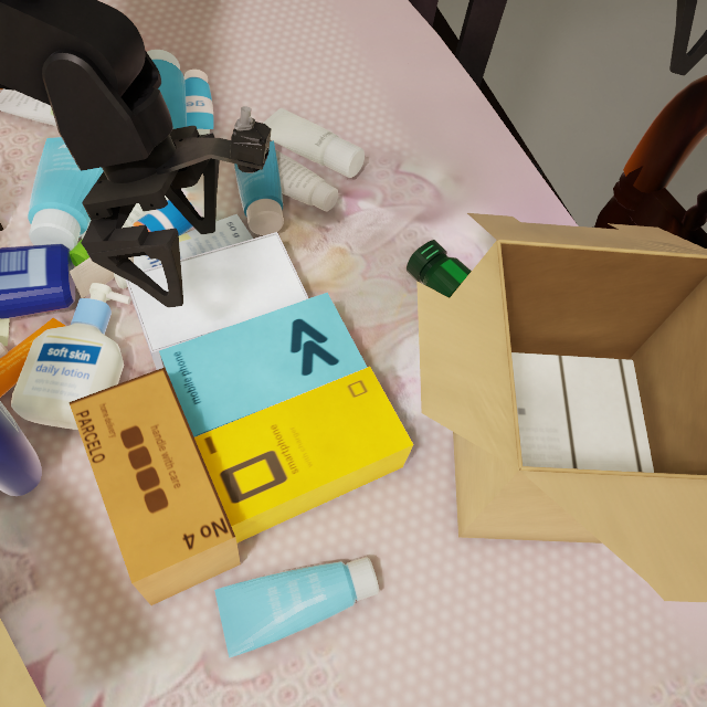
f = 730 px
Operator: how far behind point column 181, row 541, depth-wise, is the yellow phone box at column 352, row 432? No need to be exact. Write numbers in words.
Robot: ten centimetres
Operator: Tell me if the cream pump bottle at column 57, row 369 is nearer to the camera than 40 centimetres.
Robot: no
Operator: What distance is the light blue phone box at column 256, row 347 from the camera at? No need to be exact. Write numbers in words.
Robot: sixty-seven centimetres
